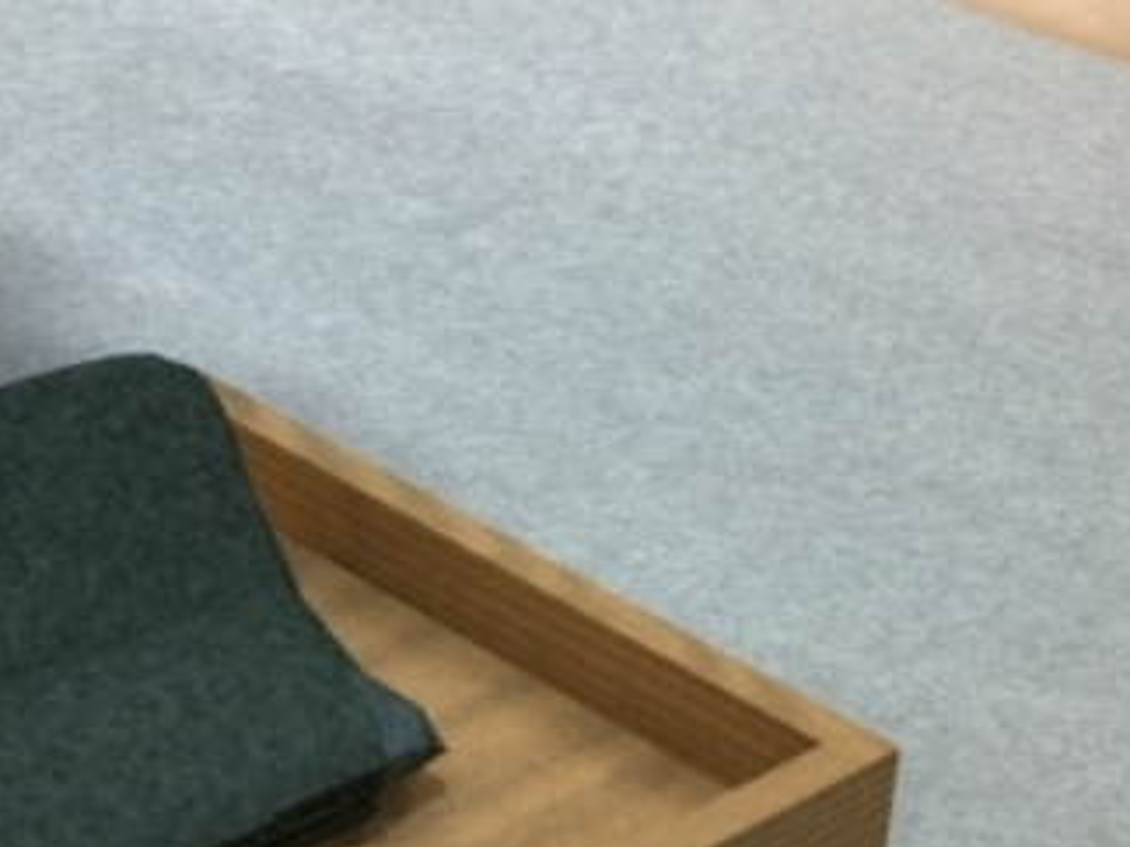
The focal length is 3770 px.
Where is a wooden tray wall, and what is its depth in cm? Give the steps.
Pixel: (439, 544)
Opposite edges: (498, 657), (550, 560)
Span in pixels = sqrt((550 - 498)^2 + (657 - 560)^2) = 110 px
Actual span ≈ 1.9 cm
Depth = focal length * actual span / span in pixels = 3770 * 1.9 / 110 = 65.1 cm
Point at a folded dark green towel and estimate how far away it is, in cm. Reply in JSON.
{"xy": [8, 726], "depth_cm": 54.9}
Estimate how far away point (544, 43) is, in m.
0.86
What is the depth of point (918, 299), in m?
0.76
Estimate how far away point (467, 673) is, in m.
0.62
